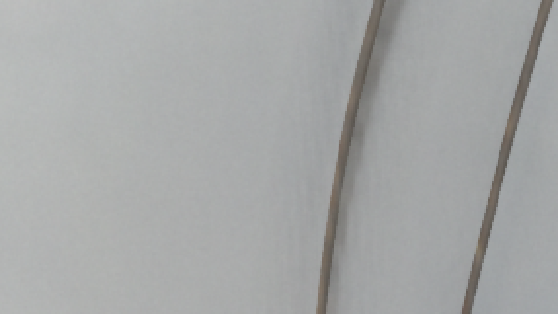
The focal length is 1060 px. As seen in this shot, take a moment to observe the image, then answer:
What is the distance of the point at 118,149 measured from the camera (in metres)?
0.099

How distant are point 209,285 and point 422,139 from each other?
26mm

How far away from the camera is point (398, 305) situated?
0.347ft

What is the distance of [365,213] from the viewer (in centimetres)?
10.1

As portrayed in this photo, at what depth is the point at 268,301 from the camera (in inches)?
4.17

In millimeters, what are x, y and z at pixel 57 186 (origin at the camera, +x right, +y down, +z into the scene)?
(-21, 3, 101)

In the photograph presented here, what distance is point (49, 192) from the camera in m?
0.101

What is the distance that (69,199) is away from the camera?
0.102 meters

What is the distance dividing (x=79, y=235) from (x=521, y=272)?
0.043m

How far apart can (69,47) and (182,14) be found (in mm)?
11

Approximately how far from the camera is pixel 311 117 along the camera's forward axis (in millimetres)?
97

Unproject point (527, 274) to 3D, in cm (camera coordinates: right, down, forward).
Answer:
(2.5, 1.2, 10.3)

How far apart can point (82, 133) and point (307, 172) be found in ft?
0.068

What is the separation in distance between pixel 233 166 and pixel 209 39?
1.3cm

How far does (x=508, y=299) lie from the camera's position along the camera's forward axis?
0.344ft

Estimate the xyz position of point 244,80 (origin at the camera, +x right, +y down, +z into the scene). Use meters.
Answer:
(-0.003, -0.007, 0.095)

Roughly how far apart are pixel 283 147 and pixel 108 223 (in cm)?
1.9

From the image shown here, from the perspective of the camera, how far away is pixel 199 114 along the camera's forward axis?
0.318 feet
